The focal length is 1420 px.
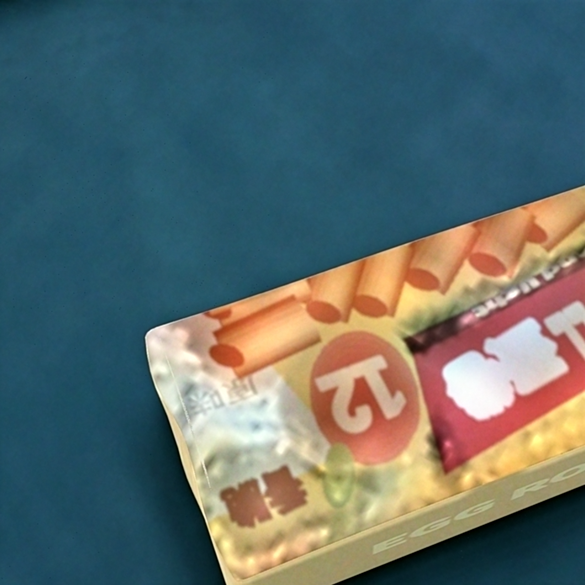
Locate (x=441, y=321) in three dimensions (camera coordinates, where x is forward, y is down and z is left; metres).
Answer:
(0.330, 0.007, -0.034)

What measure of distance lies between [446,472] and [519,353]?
0.109ft

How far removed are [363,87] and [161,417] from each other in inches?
4.39

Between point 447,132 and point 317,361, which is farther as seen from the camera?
point 447,132

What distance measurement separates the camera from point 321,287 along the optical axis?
1.096 feet

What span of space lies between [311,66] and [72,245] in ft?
0.280

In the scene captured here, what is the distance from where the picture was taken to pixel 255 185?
1.276 ft

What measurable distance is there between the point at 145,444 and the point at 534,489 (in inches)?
3.84

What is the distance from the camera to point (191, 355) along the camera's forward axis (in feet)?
1.075

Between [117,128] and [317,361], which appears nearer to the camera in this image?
[317,361]

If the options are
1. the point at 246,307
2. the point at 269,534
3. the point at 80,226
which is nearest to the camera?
the point at 269,534

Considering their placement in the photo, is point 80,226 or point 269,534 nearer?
point 269,534

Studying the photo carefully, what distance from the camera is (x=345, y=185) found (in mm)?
389

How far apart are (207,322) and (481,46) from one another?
0.131 m

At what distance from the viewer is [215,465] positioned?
12.47 inches

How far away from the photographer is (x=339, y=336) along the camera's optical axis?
0.329 meters

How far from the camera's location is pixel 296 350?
328 millimetres

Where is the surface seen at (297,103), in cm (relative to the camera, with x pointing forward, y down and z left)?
(40.0, -5.3, -0.1)

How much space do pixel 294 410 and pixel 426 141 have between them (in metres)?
0.106

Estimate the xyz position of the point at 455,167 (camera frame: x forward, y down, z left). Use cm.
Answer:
(39.0, -3.4, -4.5)

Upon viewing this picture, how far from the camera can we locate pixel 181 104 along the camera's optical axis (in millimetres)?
400

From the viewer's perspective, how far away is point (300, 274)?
0.378m

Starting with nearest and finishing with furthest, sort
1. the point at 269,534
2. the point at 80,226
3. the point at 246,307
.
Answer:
the point at 269,534
the point at 246,307
the point at 80,226
